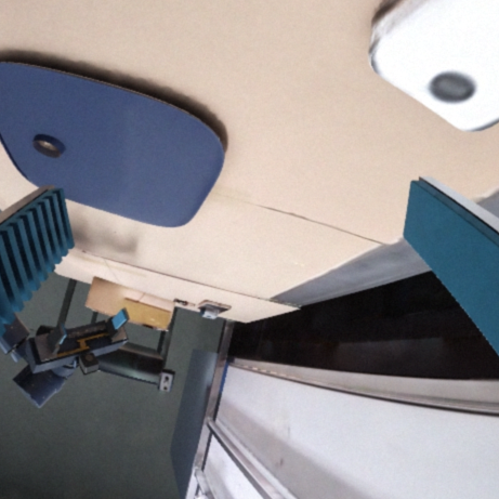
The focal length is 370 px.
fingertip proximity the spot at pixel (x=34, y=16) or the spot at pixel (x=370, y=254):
the spot at pixel (x=34, y=16)
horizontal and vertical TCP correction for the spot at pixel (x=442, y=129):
120 mm to the right, 11 mm up
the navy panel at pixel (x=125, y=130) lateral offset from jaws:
84 mm to the left
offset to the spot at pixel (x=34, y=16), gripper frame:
116 mm to the left, 77 mm up, 114 mm forward
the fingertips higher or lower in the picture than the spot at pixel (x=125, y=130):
lower
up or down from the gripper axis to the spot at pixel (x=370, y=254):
down
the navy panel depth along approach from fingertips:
181 mm
